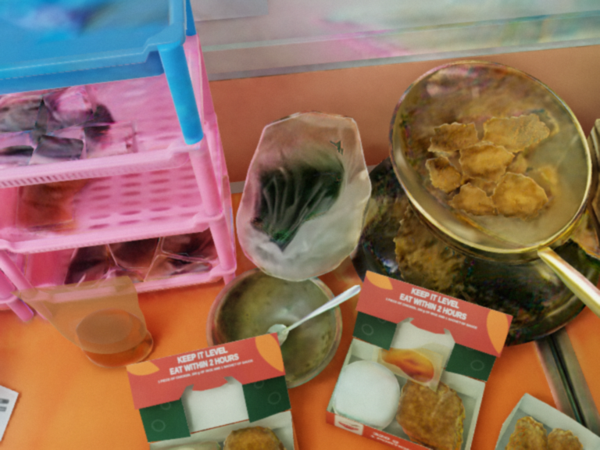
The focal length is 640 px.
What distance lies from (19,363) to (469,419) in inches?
24.38

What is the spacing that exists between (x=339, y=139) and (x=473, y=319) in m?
0.308

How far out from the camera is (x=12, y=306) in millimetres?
890

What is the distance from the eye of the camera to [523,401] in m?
0.818

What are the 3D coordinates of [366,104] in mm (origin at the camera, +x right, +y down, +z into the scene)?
(108, -198, 1047)

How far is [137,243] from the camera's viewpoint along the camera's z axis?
93.5cm

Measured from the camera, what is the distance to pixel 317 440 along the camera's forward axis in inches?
32.41

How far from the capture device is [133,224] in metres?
0.840

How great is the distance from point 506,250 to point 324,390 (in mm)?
308

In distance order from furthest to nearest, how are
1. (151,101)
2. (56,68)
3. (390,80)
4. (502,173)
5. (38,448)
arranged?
(390,80)
(502,173)
(38,448)
(151,101)
(56,68)

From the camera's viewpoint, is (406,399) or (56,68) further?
(406,399)

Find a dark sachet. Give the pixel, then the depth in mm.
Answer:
(18, 112), 740 mm

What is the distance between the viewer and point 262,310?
91.7 cm

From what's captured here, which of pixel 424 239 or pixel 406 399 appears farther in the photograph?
pixel 424 239

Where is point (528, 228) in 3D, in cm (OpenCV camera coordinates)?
(33.2, 0.5, 92.8)

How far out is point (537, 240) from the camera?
2.936 feet

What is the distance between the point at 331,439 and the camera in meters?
0.823

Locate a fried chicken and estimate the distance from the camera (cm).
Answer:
[512,201], 90.4 cm

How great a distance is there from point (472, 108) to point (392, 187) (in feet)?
0.571
